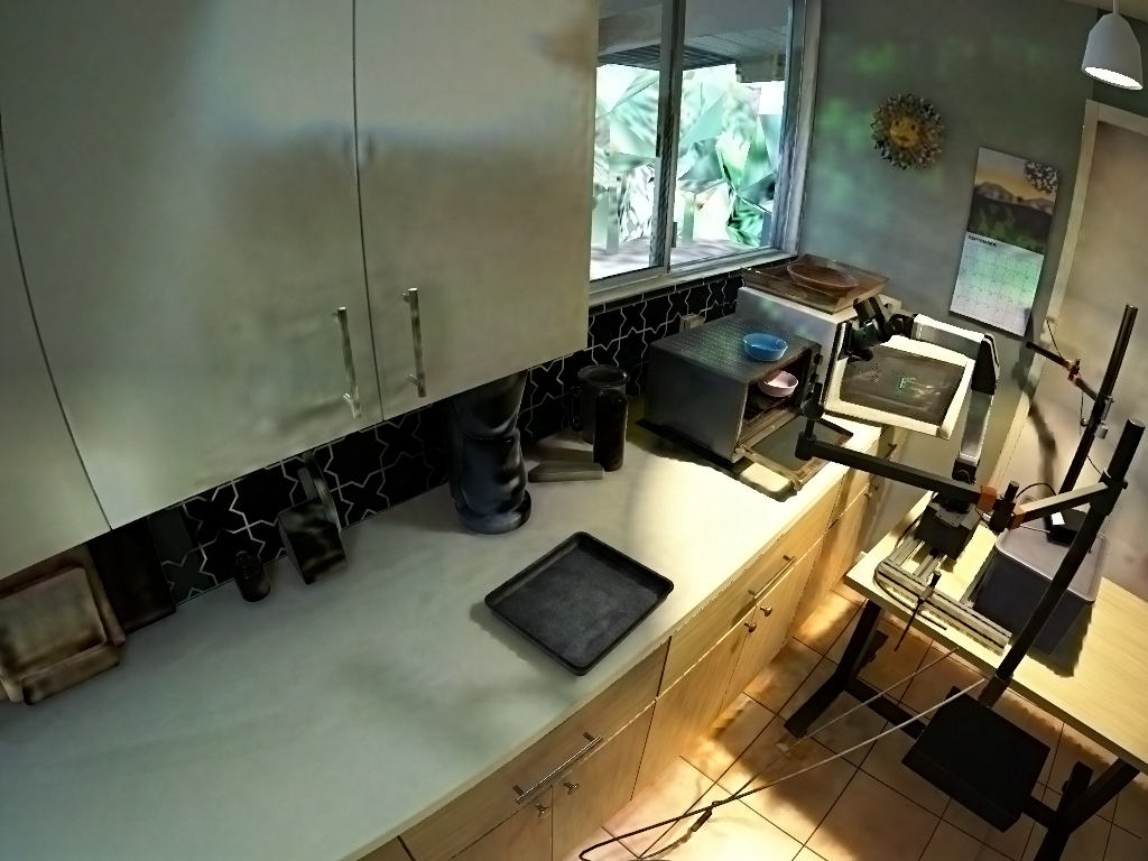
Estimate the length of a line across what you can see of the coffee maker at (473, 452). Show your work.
Physical size ≈ 16.4 cm
Endpoints: (445, 453), (521, 451)
Size in pixels = √((521 - 445)² + (453 - 451)²) = 76 px
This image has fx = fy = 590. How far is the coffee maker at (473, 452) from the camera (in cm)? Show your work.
Distance from the camera = focal length × physical size / size in pixels = 590 × 16.4 / 76 = 127.3 cm
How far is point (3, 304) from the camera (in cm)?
36.9
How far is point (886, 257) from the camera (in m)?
1.965
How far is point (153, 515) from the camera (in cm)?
88.3
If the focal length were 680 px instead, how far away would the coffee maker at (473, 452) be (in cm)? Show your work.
Distance from the camera = focal length × physical size / size in pixels = 680 × 16.4 / 76 = 146.7 cm
